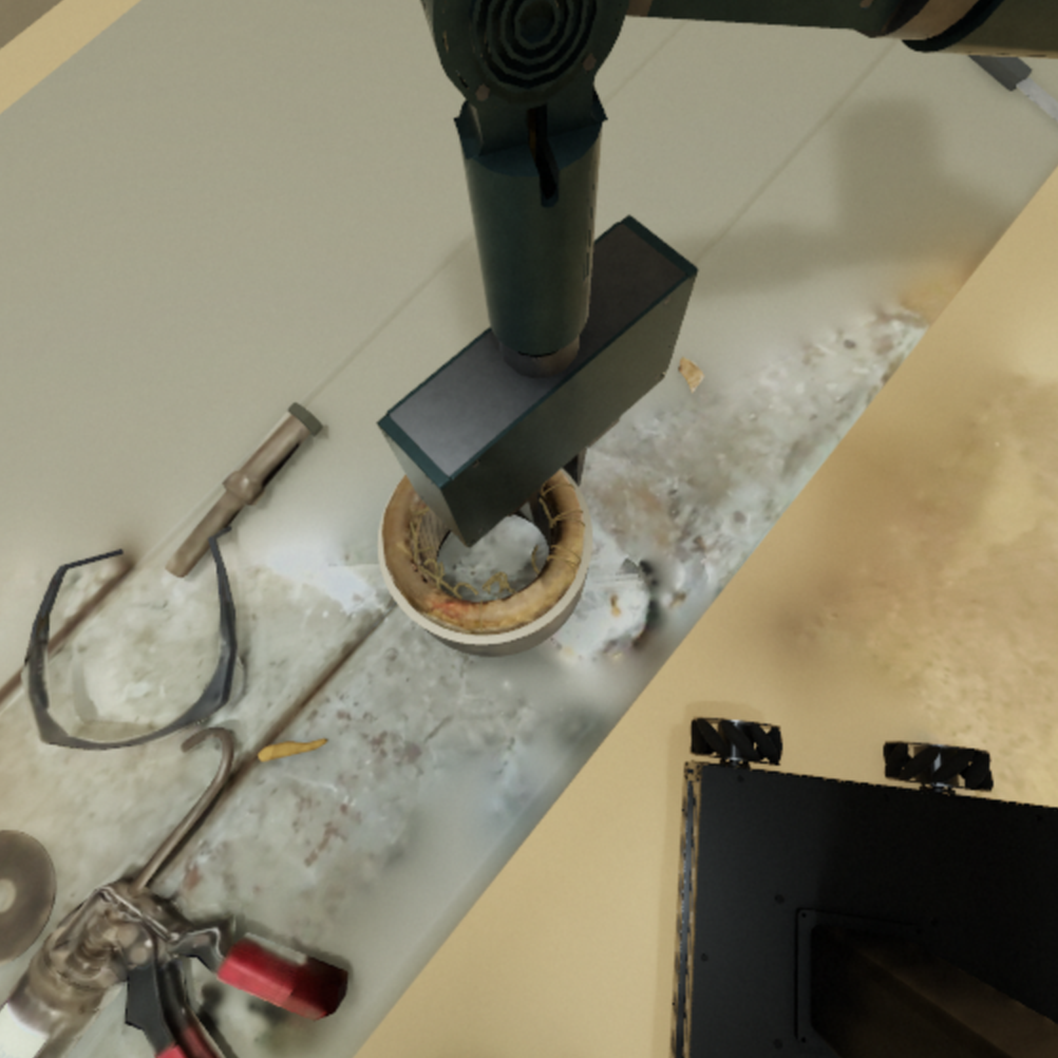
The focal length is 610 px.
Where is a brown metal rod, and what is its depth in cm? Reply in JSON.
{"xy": [185, 557], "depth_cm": 47.7}
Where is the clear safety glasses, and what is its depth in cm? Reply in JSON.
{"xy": [71, 724], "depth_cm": 45.2}
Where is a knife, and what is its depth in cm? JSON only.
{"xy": [1020, 71], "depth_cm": 55.5}
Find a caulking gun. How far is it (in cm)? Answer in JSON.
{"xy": [113, 939], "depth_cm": 39.4}
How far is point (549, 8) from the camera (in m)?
0.135
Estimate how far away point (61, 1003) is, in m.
0.368
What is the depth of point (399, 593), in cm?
39.0
